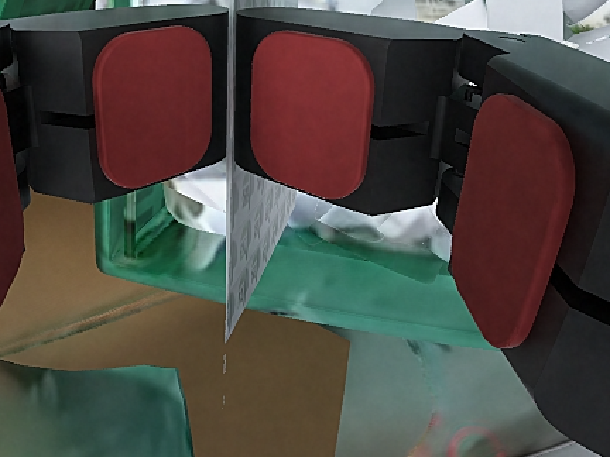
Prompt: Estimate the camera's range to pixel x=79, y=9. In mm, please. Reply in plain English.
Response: About 535 mm.

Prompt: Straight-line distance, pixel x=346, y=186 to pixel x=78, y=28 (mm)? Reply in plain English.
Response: It's about 63 mm.

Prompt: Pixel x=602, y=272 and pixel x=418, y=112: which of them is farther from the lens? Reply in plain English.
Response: I think pixel x=418, y=112.

